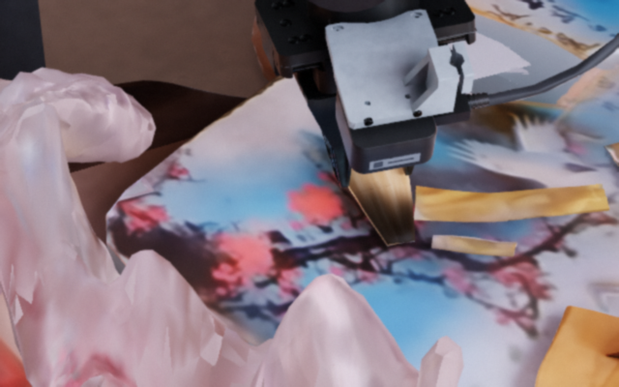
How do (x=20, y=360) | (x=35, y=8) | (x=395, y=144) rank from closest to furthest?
(x=395, y=144) < (x=20, y=360) < (x=35, y=8)

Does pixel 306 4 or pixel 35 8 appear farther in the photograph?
pixel 35 8

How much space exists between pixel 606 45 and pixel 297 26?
6.12 inches

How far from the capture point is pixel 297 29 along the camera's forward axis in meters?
1.059

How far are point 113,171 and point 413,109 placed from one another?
0.807 ft

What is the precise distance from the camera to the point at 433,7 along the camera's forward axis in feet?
3.502

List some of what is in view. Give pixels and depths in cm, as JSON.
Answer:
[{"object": "golden-tan strip", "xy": [580, 200], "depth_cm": 112.9}]

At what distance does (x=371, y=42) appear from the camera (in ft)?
3.362

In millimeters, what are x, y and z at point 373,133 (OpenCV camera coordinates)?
(31, -29, 1001)

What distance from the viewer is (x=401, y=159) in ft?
3.314

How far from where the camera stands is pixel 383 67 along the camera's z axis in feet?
3.323

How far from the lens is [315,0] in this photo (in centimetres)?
95.8

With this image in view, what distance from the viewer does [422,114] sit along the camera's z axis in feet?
3.288

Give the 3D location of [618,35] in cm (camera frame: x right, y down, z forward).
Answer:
(15.2, -7.8, 103.4)

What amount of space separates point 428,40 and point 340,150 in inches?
3.80

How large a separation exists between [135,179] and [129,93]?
0.266 feet

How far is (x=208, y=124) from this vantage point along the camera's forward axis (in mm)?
1217

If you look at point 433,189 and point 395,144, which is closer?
point 395,144
